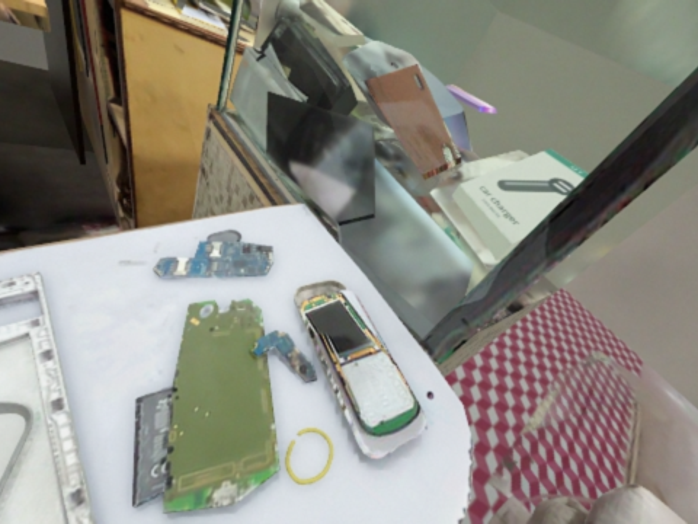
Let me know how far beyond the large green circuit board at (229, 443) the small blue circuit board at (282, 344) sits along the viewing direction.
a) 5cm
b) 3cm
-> a
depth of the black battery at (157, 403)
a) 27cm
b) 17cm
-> b
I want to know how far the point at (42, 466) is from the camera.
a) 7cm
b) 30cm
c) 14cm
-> c
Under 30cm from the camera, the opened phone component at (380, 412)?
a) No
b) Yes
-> b
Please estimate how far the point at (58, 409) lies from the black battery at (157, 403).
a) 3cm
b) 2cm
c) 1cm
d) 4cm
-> d
